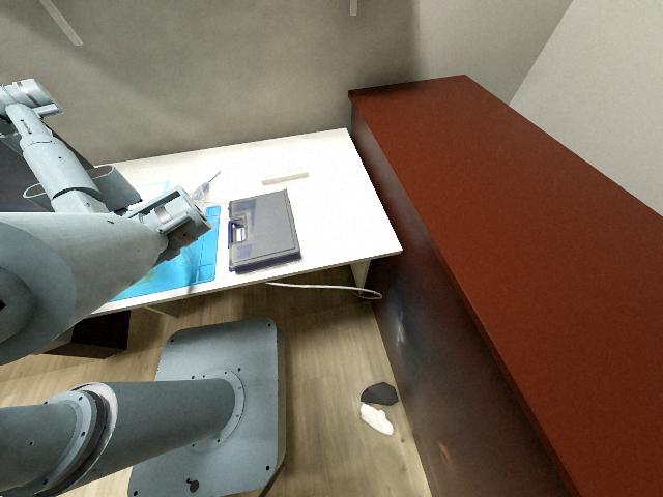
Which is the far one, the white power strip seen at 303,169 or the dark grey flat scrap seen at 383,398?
the dark grey flat scrap
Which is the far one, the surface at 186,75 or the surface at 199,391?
the surface at 186,75
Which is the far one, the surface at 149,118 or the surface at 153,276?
the surface at 149,118
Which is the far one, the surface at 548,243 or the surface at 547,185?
the surface at 547,185
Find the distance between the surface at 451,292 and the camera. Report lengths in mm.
approximately 476 mm
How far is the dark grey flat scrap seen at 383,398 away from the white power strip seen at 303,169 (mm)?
approximately 1139 mm
